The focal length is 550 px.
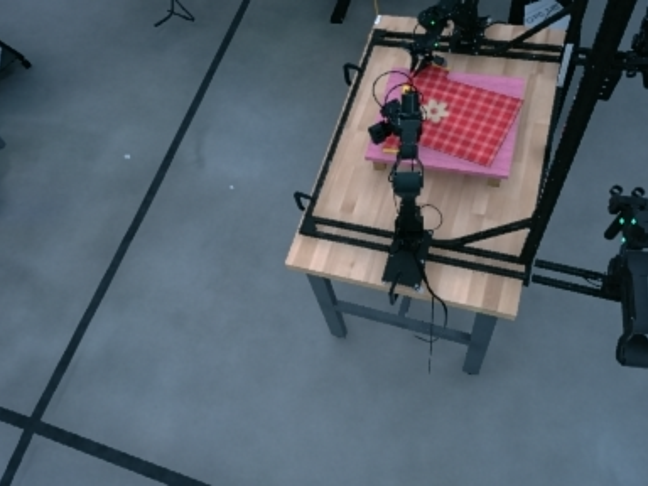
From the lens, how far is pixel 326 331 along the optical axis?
2.663 metres

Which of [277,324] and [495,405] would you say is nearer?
[495,405]

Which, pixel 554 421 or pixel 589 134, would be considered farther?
pixel 589 134

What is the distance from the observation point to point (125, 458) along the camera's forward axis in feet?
8.246

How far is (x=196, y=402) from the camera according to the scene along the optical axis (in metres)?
2.591

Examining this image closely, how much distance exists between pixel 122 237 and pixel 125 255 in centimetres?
13.0

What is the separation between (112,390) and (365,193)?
5.463 ft

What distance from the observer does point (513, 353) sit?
2.482 meters

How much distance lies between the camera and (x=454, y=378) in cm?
246.7

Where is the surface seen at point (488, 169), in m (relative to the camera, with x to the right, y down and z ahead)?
(0.533, -0.238, 1.797)

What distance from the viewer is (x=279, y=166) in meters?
3.188

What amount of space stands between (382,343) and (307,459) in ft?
2.025

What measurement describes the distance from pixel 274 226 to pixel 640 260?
6.220 feet

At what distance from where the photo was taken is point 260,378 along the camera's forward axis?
8.527ft

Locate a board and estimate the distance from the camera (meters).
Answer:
[429,162], 1.844 meters

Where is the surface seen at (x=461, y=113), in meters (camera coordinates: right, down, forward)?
(0.475, -0.447, 1.915)

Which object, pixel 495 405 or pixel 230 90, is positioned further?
pixel 230 90

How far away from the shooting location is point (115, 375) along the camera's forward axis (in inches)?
107.00
